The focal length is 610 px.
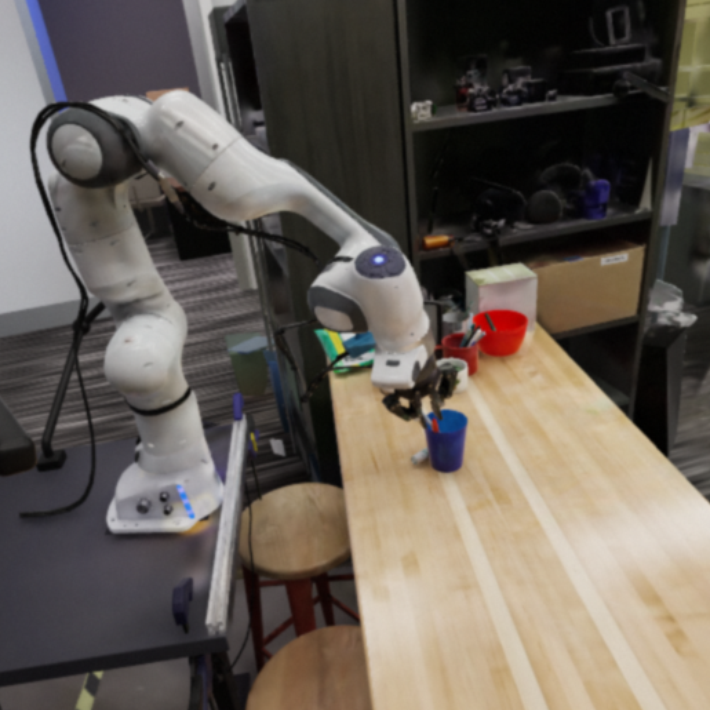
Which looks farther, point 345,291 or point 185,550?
point 185,550

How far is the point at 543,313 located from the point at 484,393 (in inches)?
35.72

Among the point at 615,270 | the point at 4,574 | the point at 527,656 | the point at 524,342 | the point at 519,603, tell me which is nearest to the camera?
the point at 527,656

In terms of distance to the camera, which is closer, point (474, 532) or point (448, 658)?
point (448, 658)

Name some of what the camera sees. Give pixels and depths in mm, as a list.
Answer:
- red mug (466, 355): 1423 mm

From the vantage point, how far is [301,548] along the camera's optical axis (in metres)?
1.438

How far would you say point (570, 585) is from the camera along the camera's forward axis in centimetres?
86.3

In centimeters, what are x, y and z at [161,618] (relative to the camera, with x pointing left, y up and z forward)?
(30.1, -41.2, 93.6)

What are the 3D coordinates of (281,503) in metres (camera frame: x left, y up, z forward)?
(0.193, -0.395, 1.597)

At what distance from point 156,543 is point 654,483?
88.8 centimetres

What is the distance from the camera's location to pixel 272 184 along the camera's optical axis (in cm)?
86.9

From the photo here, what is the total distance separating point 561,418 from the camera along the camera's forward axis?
4.111 ft

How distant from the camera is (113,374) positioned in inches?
36.56

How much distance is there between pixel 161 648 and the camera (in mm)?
891

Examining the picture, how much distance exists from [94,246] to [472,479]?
0.740 metres

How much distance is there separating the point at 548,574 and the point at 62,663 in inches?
28.72

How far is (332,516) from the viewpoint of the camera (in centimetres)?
153.1

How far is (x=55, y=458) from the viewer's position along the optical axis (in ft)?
4.416
